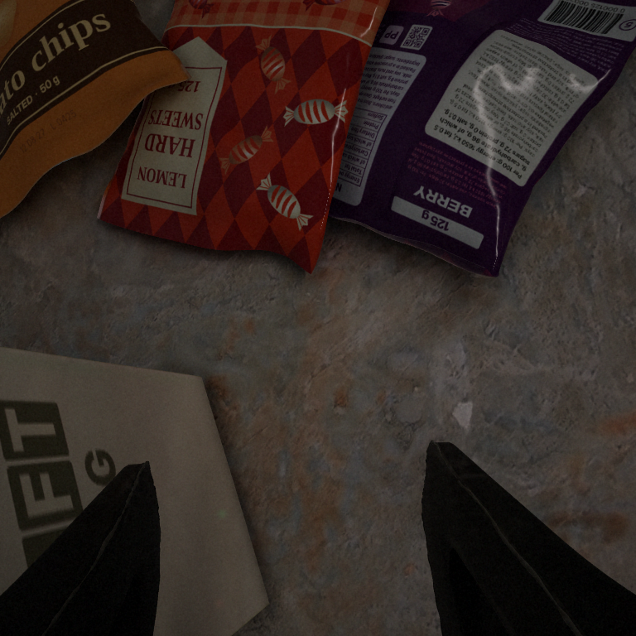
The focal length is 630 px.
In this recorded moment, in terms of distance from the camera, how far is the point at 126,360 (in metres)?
0.328

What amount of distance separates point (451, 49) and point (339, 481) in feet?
0.645

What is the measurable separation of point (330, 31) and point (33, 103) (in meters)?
0.158

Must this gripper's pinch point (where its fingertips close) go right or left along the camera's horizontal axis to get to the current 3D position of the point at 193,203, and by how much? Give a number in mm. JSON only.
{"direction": "left", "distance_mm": 59}

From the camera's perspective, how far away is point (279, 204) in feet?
0.965

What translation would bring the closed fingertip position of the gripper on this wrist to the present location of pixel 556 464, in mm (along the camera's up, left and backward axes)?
(-36, -103, -169)

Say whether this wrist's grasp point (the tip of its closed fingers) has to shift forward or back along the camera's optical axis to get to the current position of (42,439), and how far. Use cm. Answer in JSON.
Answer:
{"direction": "forward", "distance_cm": 9.0}

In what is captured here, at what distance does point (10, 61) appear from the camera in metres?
0.338

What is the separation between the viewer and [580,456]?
0.262 meters

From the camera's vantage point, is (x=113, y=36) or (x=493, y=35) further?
(x=113, y=36)

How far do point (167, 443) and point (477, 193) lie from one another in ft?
0.536

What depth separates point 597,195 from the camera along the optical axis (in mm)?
281

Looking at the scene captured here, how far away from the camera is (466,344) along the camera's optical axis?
28.4 centimetres

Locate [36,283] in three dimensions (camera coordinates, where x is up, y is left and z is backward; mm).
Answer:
(19, 157, -353)

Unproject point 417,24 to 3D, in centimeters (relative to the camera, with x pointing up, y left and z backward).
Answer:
(13.4, -4.5, -28.8)

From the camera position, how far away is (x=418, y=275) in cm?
29.6

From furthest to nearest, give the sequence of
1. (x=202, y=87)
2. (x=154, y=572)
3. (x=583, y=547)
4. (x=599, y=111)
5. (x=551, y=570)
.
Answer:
(x=202, y=87) > (x=599, y=111) > (x=583, y=547) > (x=154, y=572) > (x=551, y=570)

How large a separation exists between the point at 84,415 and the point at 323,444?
0.388 ft

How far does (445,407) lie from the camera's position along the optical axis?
0.921 ft

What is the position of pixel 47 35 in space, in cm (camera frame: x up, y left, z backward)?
(14.6, 13.9, -32.7)

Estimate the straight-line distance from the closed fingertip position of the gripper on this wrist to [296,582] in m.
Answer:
0.210

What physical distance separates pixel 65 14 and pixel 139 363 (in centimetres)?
18.3

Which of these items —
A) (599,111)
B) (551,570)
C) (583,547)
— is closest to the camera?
(551,570)

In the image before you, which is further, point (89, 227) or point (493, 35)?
point (89, 227)

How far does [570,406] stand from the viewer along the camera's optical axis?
267 millimetres

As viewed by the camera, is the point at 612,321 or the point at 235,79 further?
the point at 235,79

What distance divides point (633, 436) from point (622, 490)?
2.2 centimetres
